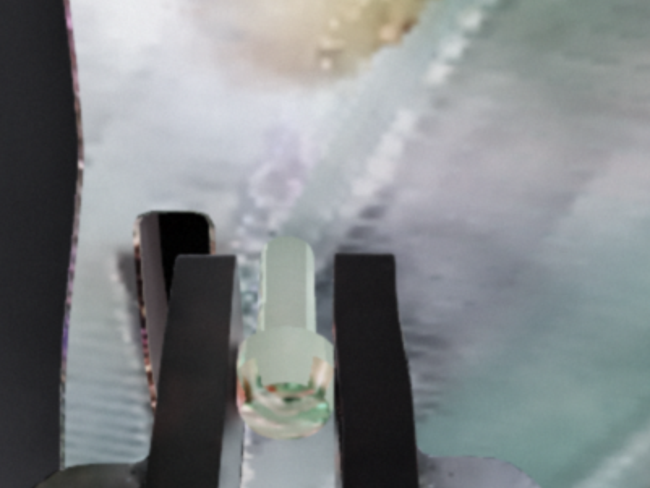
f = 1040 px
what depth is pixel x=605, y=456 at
16.1 cm
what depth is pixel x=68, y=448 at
15.7 cm
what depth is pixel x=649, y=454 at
16.1 cm
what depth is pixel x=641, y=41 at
11.3 cm
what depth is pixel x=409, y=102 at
11.8 cm
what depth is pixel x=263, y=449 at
15.8 cm
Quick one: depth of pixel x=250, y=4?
10.9 cm
